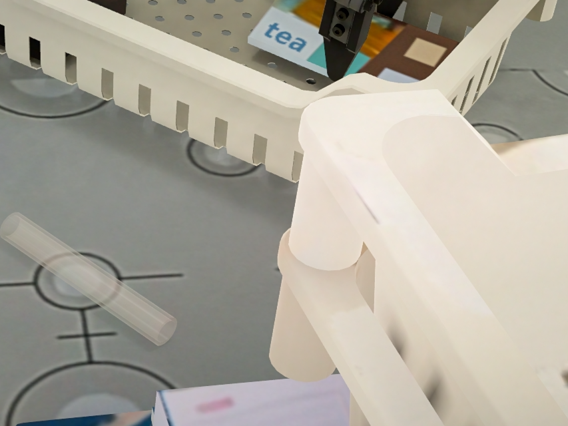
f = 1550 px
Query: Which is closest to the camera between the spot at pixel (410, 325) and the spot at pixel (259, 407)?
Result: spot at pixel (410, 325)
Query: Let me know the depth of the clear tube at (86, 280). Report lengths in m. Round it. Leave out the unit.
Result: 0.63
Query: Would you say the spot at pixel (494, 295) or the spot at pixel (406, 263) is farther from the camera?
Result: spot at pixel (494, 295)
Query: What's the length of the vector from the clear tube at (86, 280) to the spot at pixel (410, 325), in m? Round it. Leave out the unit.
Result: 0.29
